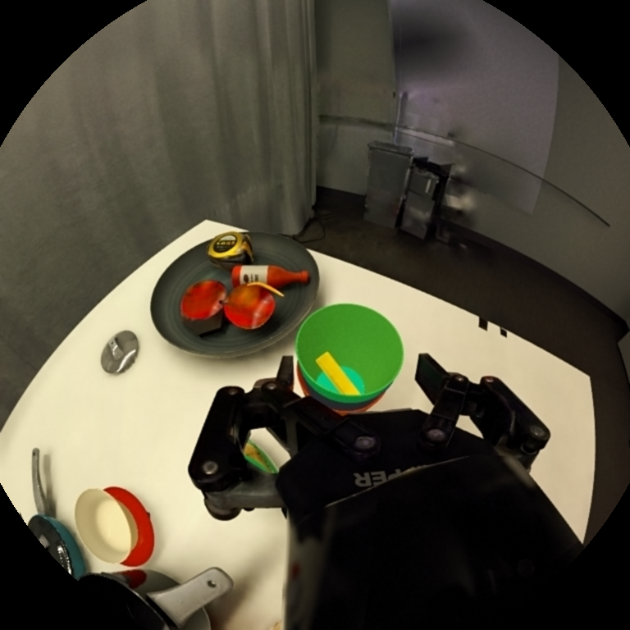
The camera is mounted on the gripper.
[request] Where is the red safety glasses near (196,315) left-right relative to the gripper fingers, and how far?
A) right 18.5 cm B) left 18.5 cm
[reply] B
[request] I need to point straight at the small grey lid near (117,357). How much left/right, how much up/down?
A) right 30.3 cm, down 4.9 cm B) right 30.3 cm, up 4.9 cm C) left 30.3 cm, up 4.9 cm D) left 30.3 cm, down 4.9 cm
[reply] D
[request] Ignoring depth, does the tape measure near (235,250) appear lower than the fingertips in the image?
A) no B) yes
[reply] A
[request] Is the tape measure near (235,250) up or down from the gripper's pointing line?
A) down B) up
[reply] B
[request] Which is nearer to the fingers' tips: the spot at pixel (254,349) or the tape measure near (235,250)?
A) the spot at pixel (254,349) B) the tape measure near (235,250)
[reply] A
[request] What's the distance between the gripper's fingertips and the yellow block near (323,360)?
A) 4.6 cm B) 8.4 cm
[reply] A
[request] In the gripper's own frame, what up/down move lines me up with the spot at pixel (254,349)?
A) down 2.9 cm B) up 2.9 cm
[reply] A
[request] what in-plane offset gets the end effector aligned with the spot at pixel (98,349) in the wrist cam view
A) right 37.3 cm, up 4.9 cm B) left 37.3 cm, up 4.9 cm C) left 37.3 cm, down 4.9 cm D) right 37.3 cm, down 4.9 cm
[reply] C
